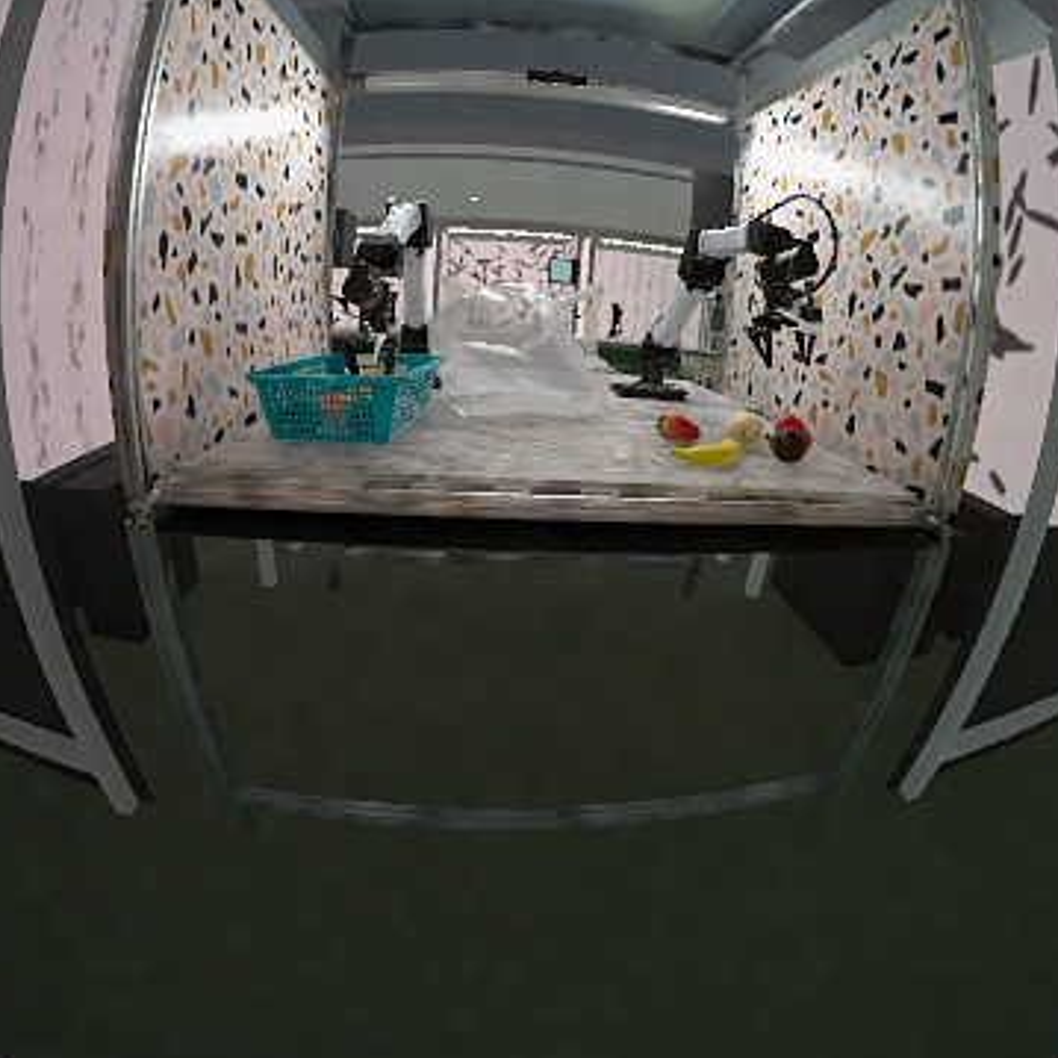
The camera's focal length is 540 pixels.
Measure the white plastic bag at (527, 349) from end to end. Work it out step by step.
Physical size ≈ 30.6 cm
Endpoints: (431, 349), (579, 349)
Apparent size = 579 - 431 = 148 px
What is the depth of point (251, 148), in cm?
86.5
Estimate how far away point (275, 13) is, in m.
0.787
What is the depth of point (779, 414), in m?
1.301
